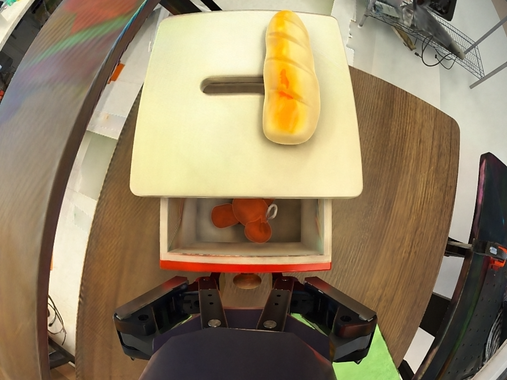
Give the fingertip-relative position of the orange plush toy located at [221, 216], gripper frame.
25 millimeters left; 44 millimeters up; 22 millimeters forward.

